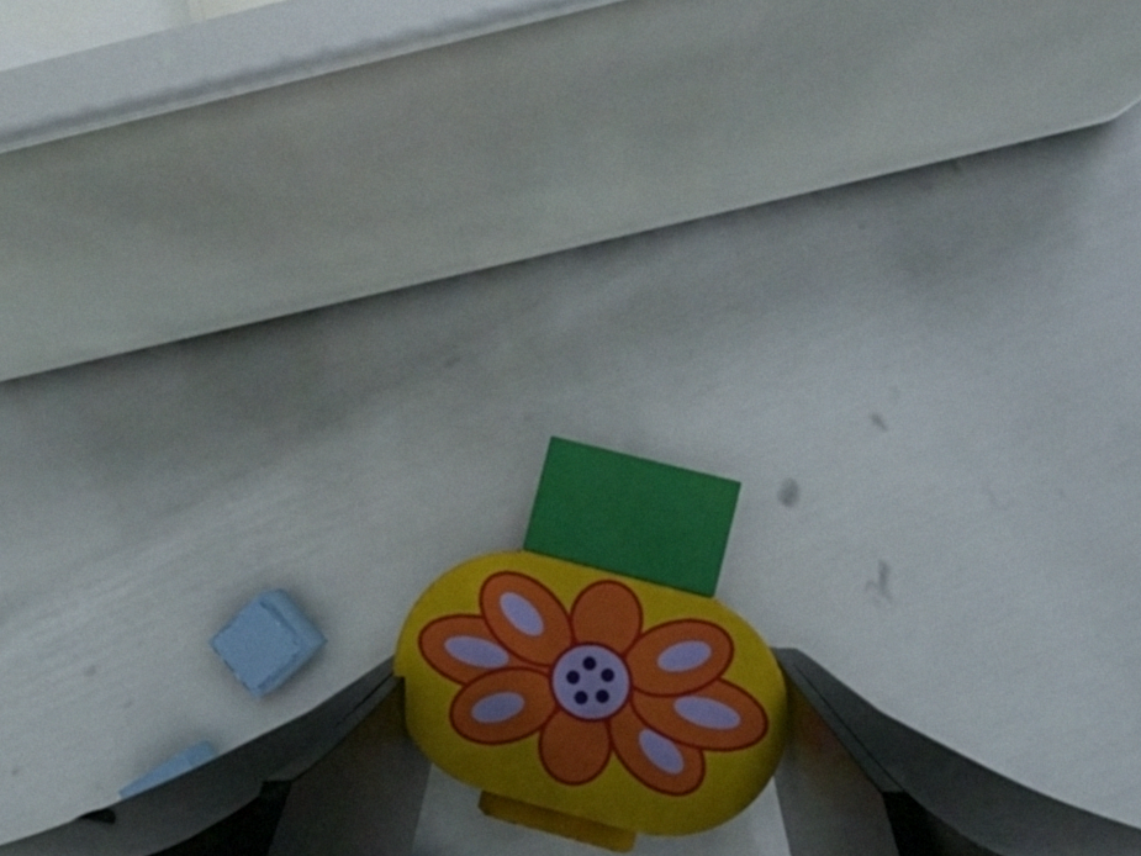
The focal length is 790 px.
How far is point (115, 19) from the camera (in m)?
0.180
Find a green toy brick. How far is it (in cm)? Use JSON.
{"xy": [671, 549], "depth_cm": 12.7}
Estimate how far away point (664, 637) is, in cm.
12.6
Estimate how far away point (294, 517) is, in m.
0.177
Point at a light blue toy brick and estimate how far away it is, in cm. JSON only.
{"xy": [275, 630], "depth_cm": 16.4}
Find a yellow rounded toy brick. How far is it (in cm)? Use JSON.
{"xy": [600, 754], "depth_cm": 12.5}
